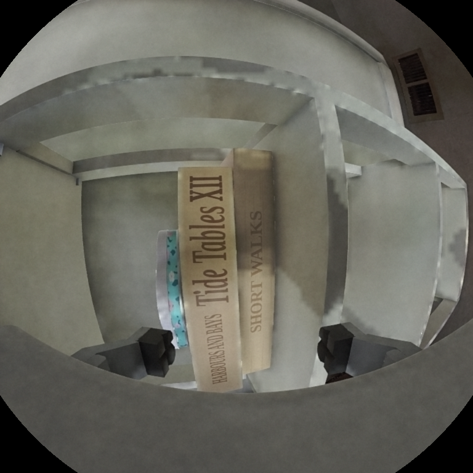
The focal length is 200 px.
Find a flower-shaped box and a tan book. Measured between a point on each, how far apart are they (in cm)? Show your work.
Flower-shaped box: at (166, 318), depth ≈ 12.8 cm
Tan book: at (222, 337), depth ≈ 13.4 cm
Gap across the image ≈ 4.3 cm
Depth gap = 13.4 − 12.8 = 0.6 cm
Total distance = √(gap across the image² + depth gap²) = √(4.3² + 0.6²) = 4.3 cm
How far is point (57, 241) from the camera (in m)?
0.148
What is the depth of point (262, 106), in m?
0.101
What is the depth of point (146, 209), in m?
0.257
